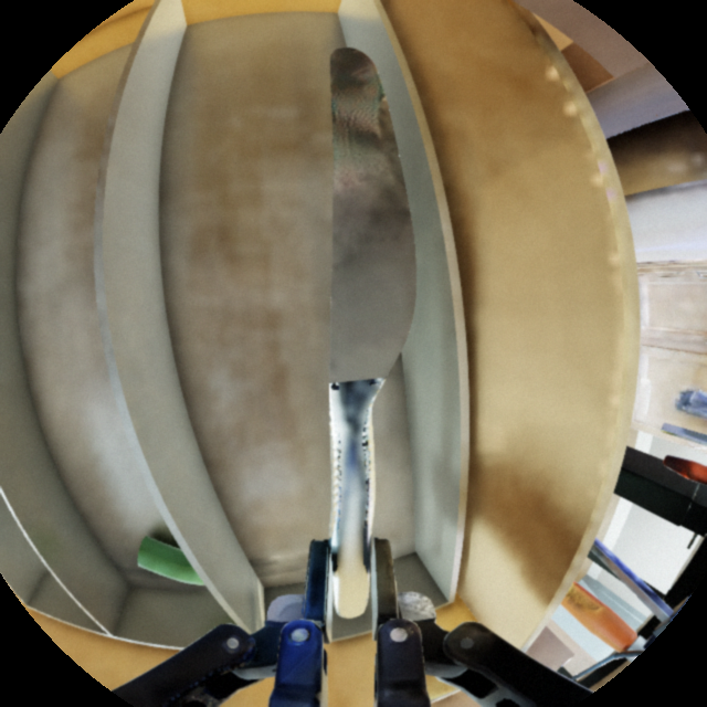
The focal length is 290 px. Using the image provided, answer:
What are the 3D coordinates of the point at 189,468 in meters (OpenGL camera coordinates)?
(-0.072, -0.051, -0.104)

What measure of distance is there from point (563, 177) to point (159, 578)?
28.0 cm

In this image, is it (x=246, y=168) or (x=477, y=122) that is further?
(x=246, y=168)

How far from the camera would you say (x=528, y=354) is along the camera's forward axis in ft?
0.232

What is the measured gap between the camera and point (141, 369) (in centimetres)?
8.2

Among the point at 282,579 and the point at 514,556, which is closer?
the point at 514,556

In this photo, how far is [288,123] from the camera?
111mm

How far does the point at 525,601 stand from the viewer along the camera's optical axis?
6.9 cm

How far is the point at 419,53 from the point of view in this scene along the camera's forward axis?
68 mm

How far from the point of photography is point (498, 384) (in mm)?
86

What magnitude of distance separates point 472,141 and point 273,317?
105 mm

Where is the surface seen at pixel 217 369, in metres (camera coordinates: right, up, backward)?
(-0.062, -0.007, -0.121)

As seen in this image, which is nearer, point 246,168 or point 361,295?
point 361,295

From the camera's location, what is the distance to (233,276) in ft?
0.385

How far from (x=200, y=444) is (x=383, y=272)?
0.118 meters

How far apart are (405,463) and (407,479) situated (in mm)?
12

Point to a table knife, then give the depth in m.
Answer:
[359,175], 0.065 m

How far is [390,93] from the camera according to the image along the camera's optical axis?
87 mm
